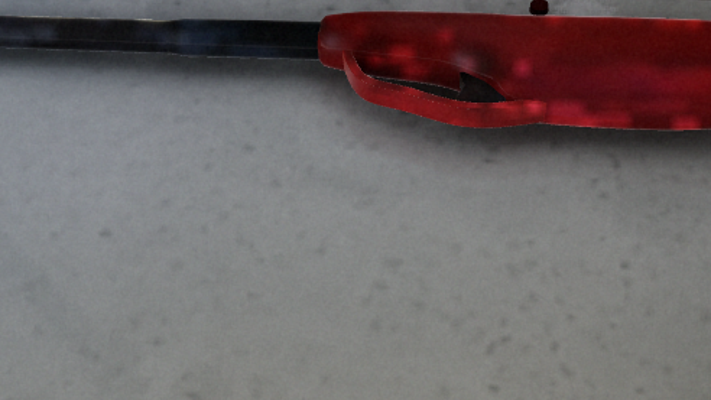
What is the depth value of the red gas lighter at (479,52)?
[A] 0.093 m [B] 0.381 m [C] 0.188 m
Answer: B
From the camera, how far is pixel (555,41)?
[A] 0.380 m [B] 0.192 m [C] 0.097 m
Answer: A
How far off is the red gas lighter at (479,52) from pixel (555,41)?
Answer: 0.023 m
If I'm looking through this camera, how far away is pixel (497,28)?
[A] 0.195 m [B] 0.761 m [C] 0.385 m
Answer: C
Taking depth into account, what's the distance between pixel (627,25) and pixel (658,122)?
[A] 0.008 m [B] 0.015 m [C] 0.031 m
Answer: C
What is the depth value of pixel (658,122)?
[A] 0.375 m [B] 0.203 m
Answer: A
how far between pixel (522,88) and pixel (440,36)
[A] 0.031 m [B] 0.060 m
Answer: A
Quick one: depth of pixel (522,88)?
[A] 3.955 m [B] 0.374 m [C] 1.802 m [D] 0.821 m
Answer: B
